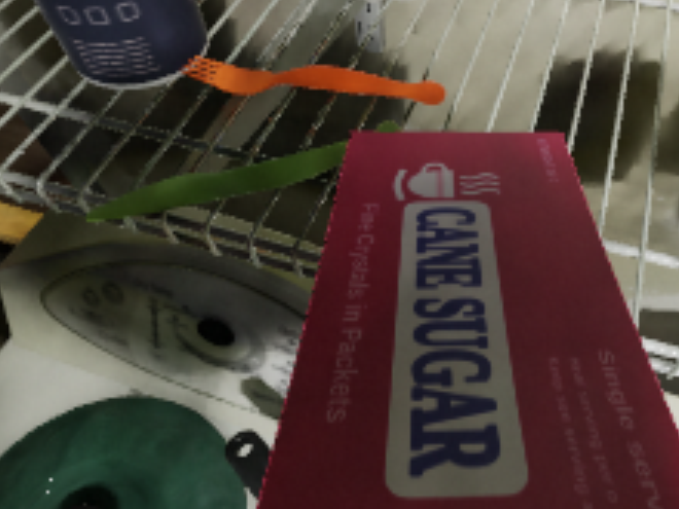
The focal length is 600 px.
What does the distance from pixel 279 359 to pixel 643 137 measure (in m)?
0.408

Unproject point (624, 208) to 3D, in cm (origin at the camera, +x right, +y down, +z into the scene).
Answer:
(33.4, -5.4, 64.3)

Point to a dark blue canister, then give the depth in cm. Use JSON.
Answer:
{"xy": [109, 23], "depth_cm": 35.6}

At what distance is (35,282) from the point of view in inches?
23.87

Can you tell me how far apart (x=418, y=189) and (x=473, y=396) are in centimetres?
7.1

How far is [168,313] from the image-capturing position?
0.555m

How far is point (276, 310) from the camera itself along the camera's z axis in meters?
0.504

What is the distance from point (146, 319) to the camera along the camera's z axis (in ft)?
1.869

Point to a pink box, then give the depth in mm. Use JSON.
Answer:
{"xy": [535, 451], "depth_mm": 91}

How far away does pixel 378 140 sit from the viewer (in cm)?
18.5

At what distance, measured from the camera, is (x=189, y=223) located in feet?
1.121

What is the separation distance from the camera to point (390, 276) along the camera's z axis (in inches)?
5.16

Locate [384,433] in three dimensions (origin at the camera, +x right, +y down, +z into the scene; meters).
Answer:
(0.008, 0.029, 0.099)

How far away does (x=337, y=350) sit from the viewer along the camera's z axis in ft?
0.380
